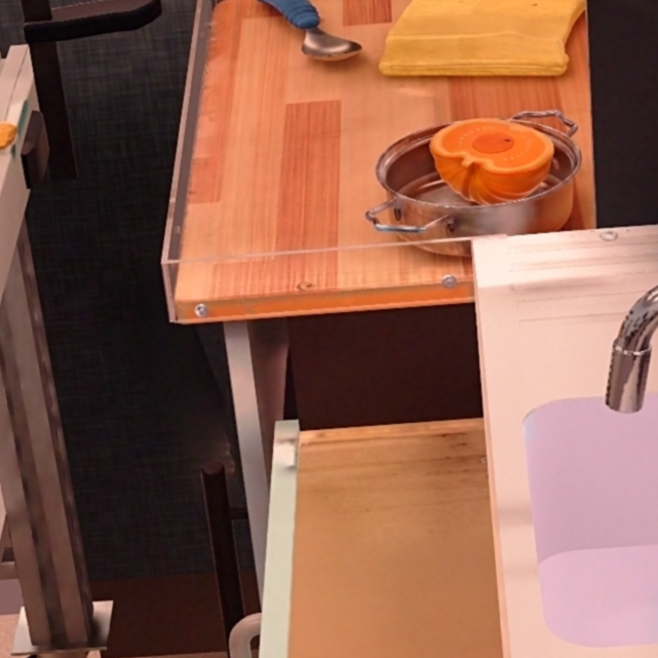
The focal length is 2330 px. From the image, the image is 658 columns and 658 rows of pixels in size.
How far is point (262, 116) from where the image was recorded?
1.26 m

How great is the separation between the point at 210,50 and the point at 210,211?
213mm

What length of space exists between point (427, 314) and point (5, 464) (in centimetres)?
50.5

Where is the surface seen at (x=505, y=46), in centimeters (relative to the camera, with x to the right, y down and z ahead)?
(9.8, -15.7, 129.3)

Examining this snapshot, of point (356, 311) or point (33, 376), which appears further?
point (33, 376)

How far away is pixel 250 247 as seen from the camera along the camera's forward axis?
1.13 meters

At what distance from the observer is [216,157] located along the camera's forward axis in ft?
4.01

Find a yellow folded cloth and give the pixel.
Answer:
[475,25]

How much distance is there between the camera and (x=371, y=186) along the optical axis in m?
1.18

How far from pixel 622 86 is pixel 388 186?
148 mm

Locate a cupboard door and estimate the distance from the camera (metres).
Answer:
(280, 586), 1.012 metres

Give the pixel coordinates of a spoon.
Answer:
(291, 0)

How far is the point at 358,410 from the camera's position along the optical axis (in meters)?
1.12

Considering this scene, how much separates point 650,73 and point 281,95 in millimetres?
308

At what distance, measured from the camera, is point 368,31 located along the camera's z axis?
53.39 inches

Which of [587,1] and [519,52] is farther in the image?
[519,52]

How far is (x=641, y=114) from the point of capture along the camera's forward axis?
1037mm

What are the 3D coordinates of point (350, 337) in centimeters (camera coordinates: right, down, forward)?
(1.0, 0.4, 109.8)

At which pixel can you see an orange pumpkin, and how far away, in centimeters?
(509, 151), 112.2 centimeters

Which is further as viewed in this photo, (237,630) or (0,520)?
(0,520)

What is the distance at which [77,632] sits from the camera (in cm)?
158.2
